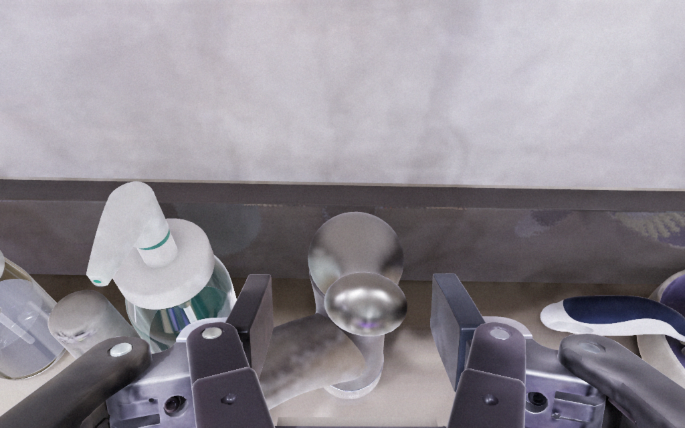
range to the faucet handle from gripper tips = 1.4 cm
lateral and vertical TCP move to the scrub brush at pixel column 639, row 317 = 20.3 cm to the right, then 8.2 cm down
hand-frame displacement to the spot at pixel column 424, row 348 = 6.3 cm to the right, then 13.1 cm down, then 16.9 cm forward
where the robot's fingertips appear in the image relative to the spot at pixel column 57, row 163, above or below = below
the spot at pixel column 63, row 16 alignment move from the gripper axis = 14.9 cm to the left, then 10.7 cm up
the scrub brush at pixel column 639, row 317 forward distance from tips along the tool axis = 13.1 cm
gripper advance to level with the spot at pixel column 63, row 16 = 10.8 cm
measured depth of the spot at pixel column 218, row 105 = 27.2 cm
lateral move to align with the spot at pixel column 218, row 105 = 8.0 cm to the left
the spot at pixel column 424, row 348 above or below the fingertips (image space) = below
